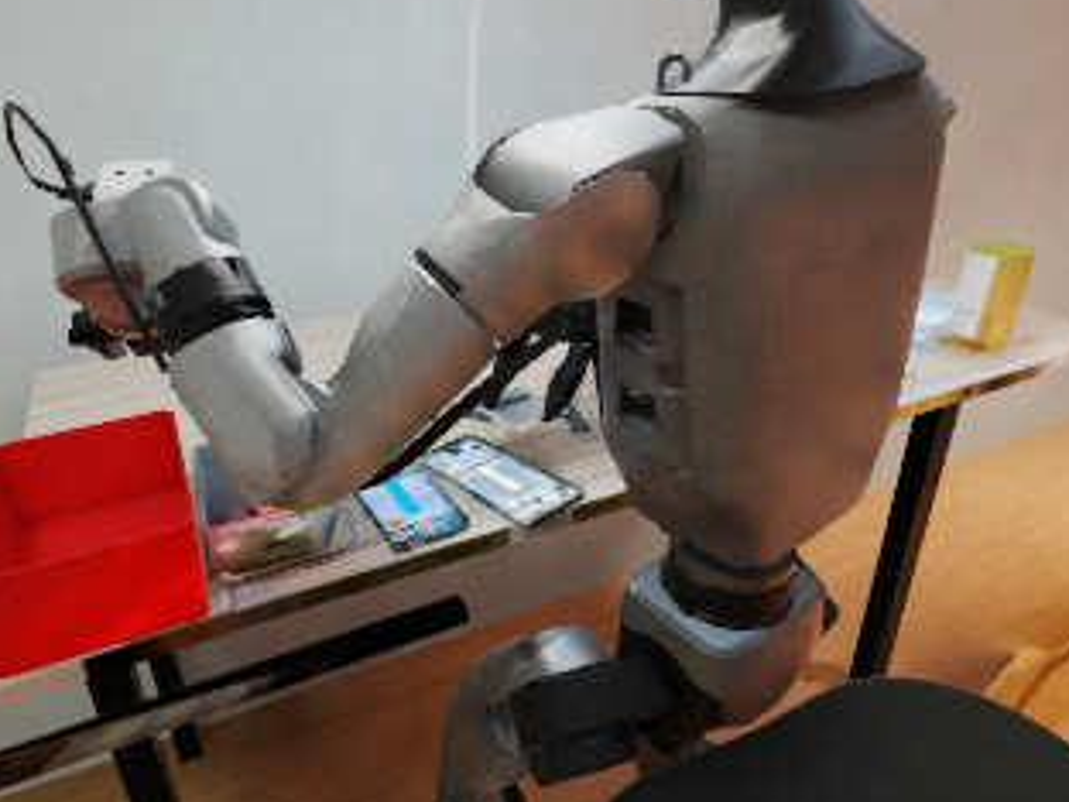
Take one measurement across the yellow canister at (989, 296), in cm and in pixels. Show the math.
True span ≈ 12.7 cm
Endpoints: (975, 349), (1004, 243)
Apparent span = √((1004 - 975)² + (349 - 243)²) = 110 px
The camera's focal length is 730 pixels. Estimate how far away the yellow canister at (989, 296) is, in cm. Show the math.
Distance = focal length × true span / apparent span = 730 × 12.7 / 110 = 84.3 cm
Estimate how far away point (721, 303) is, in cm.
36.6
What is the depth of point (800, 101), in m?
0.345
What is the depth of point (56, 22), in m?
0.884
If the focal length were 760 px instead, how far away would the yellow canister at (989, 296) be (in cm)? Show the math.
Distance = focal length × true span / apparent span = 760 × 12.7 / 110 = 87.7 cm
